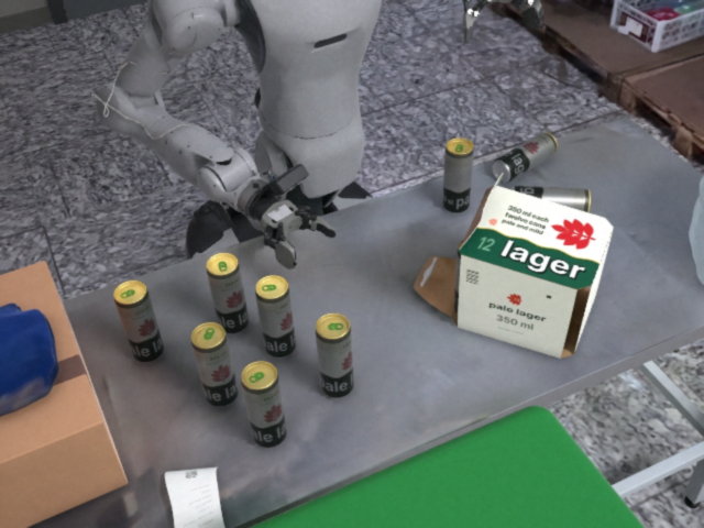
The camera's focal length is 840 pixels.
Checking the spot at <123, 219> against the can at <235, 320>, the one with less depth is the can at <235, 320>.
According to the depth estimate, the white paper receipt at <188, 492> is 1.26 metres from the camera.
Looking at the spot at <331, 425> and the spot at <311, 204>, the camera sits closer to the spot at <331, 425>.
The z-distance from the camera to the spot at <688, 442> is 2.31 metres.
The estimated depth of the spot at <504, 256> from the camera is 1.38 metres.
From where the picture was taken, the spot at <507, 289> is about 1.39 metres away.
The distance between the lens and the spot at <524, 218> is 1.45 metres.
